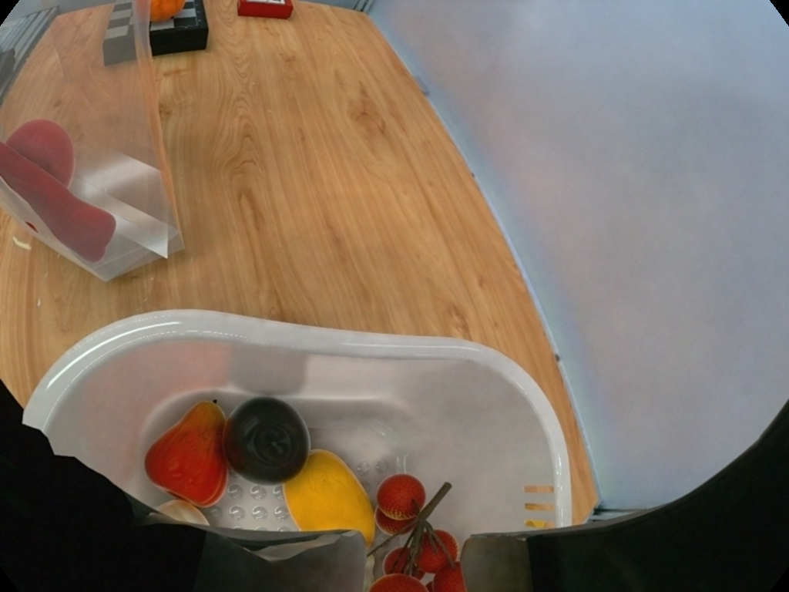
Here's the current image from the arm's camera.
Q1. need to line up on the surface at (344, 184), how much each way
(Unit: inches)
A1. 2.4 inches to the left, then 6.6 inches up

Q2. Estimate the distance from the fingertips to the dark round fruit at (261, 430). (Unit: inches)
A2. 5.7 inches

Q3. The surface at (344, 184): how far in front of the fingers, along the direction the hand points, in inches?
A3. 11.9 inches

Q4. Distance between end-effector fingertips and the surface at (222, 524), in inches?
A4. 8.5 inches

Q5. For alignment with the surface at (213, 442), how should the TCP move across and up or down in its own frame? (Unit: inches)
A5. 4.8 inches to the left, then 1.8 inches down

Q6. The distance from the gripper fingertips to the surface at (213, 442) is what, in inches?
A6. 6.7 inches

